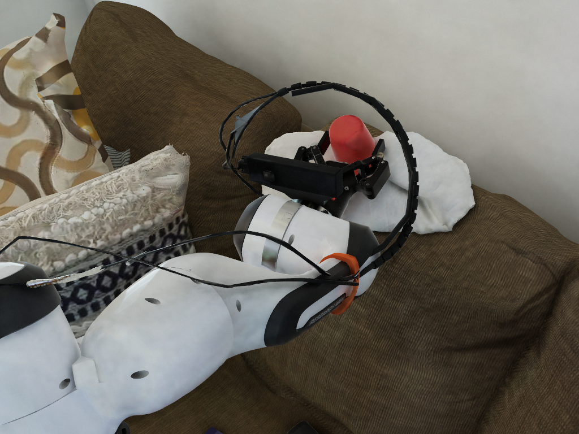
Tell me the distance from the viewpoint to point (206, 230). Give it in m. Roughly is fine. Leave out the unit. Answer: 1.25
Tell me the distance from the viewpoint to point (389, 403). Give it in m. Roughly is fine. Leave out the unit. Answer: 1.02
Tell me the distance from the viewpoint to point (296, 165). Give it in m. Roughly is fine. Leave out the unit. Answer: 0.92
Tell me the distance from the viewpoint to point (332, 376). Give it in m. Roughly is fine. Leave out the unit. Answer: 1.08
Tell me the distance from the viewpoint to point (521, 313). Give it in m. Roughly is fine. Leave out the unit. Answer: 0.91
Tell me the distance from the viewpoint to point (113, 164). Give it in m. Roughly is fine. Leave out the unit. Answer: 1.36
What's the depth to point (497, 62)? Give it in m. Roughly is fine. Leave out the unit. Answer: 1.05
